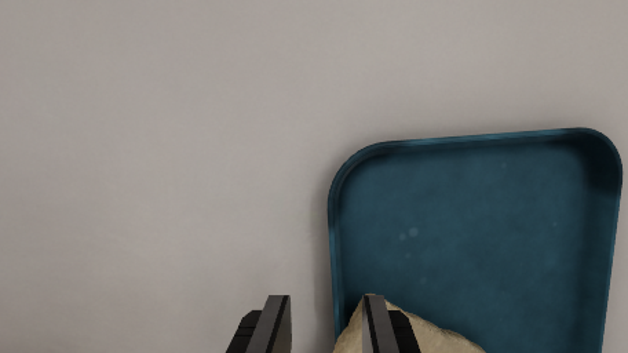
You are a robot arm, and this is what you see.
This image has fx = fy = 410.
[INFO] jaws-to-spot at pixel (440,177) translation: 2.4 inches to the right / 1.2 inches up / 4.1 inches forward
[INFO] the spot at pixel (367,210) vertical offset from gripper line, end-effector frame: 0.6 inches up
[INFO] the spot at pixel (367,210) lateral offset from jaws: 0.8 inches to the right
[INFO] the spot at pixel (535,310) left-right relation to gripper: right
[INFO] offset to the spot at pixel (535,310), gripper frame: 5.1 inches to the right / 2.3 inches down / 4.6 inches forward
